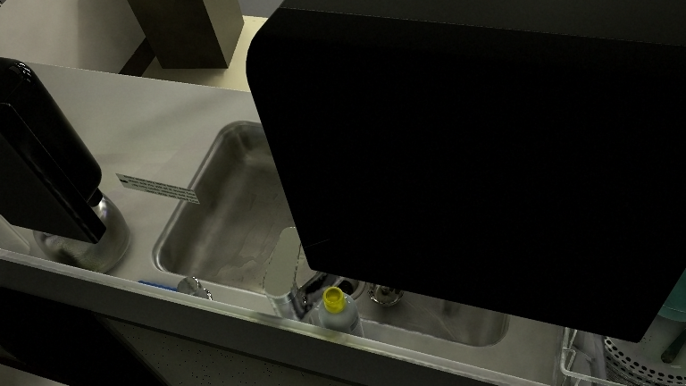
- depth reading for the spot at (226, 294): 46.9 inches
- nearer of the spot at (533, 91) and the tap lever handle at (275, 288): The spot at (533, 91)
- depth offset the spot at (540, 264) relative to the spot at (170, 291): -16.9 inches
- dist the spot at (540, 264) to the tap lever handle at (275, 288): 19.5 inches
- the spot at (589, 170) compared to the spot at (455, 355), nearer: The spot at (589, 170)
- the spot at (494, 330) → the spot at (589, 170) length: 31.2 inches
